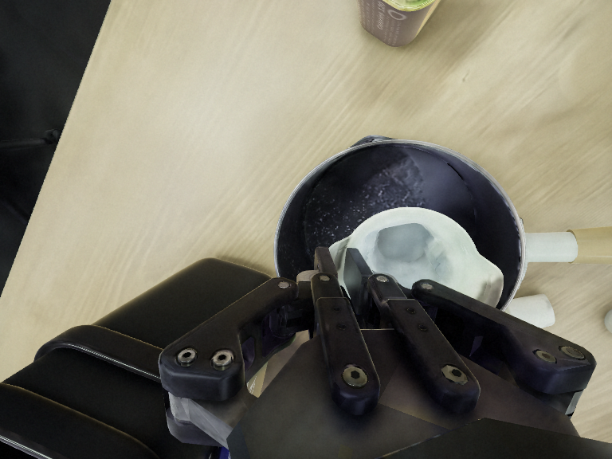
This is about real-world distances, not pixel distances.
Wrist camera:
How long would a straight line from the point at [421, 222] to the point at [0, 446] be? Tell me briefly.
It's about 27.4 centimeters.

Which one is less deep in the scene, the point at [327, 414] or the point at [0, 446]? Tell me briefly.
Closer: the point at [327, 414]

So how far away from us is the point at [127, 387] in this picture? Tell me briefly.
That's 14.8 centimeters.

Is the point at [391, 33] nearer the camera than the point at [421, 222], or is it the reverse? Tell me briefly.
the point at [421, 222]

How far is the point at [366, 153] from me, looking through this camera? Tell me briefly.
Maybe 24.9 centimeters.

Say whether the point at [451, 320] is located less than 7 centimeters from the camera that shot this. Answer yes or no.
no

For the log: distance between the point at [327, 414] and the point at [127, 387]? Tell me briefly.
Just about 13.3 centimeters.

